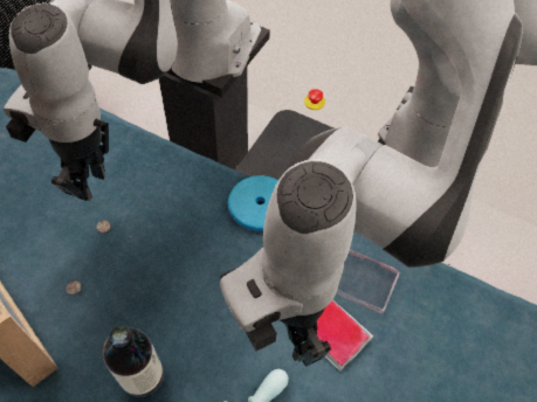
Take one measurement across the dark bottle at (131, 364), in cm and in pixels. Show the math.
Actual size ≈ 6.4 cm
Opposite edges: (112, 374), (155, 353)
Apparent size = sqrt((155 - 112)^2 + (374 - 353)^2) = 48 px
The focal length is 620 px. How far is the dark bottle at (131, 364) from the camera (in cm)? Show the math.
Distance from the camera = focal length * actual size / apparent size = 620 * 6.4 / 48 = 82.7 cm
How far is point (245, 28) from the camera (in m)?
1.302
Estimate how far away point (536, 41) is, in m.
0.836
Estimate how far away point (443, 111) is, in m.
0.997
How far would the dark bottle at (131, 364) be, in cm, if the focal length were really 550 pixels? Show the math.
Distance from the camera = focal length * actual size / apparent size = 550 * 6.4 / 48 = 73.3 cm
